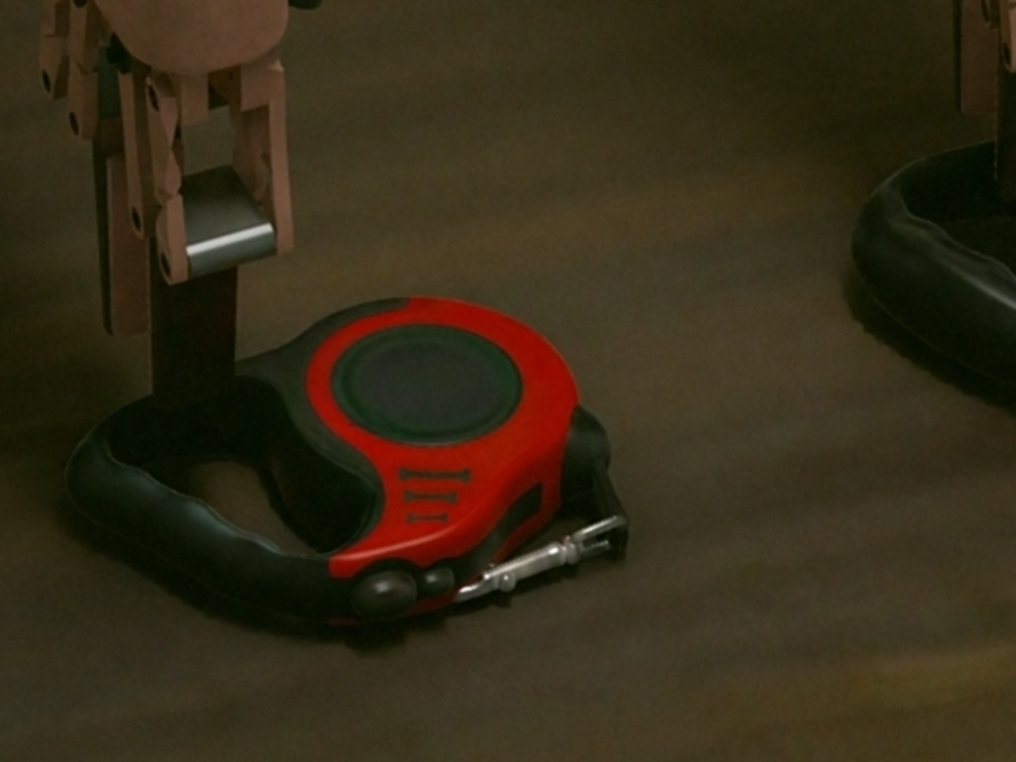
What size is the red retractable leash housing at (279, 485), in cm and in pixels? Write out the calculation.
True size ≈ 12.4 cm
Endpoints: (107, 529), (587, 409)
Apparent size = √((587 - 107)² + (529 - 409)²) = 495 px
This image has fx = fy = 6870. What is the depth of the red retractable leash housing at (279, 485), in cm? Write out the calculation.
Depth = focal length · true size / apparent size = 6870 · 12.4 / 495 = 172.1 cm
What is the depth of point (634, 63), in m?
1.865
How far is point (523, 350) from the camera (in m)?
1.729
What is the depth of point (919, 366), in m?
1.768
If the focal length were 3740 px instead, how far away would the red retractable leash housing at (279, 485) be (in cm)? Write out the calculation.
Depth = focal length · true size / apparent size = 3740 · 12.4 / 495 = 93.7 cm
